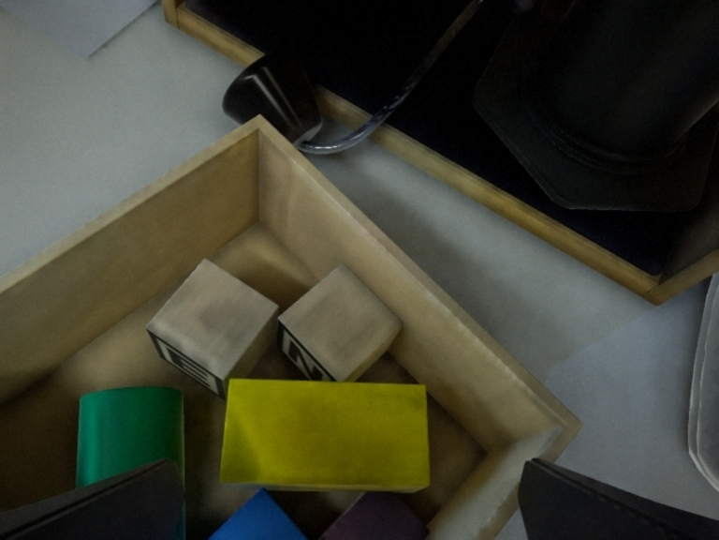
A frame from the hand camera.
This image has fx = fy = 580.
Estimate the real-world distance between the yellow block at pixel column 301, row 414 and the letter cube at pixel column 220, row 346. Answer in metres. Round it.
0.03 m.

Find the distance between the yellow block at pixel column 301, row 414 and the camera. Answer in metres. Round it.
0.17 m.

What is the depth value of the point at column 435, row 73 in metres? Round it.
0.26 m.

